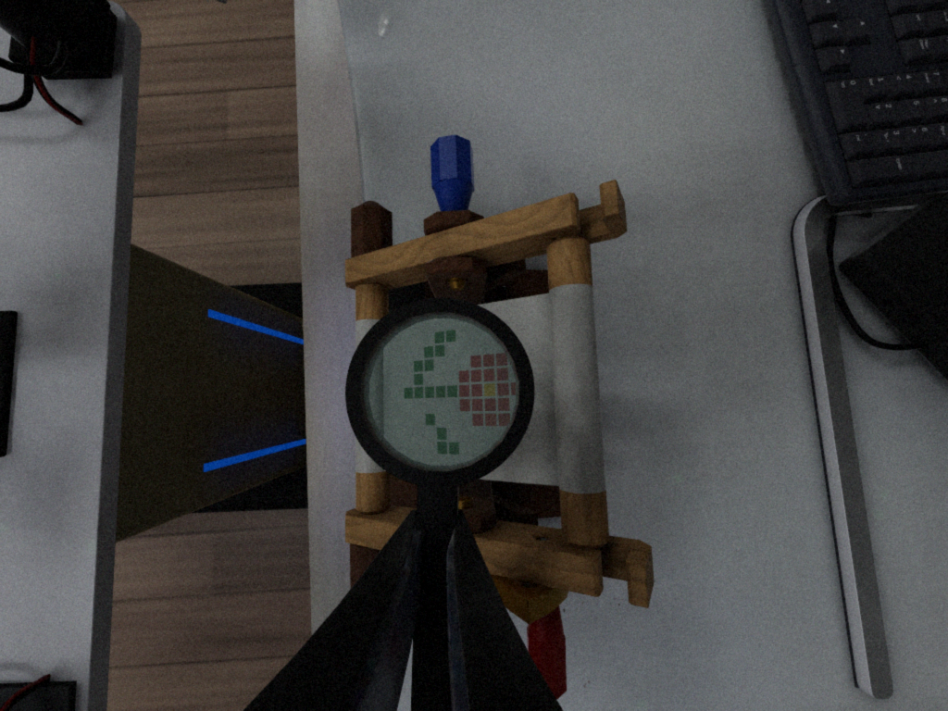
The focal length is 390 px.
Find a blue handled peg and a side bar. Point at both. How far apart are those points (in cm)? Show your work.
Blue handled peg: pixel (443, 164), depth ≈ 16.7 cm
Side bar: pixel (401, 259), depth ≈ 17.3 cm
Difference in the image plane ≈ 4.4 cm
Depth difference = 17.3 − 16.7 = 0.6 cm
Distance = √(difference in the image plane² + depth difference²) = √(4.4² + 0.6²) = 4.4 cm
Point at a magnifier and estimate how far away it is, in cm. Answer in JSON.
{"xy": [430, 365], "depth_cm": 10.2}
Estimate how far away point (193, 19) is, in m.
1.20
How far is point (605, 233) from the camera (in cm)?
14.5
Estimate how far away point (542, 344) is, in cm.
14.8
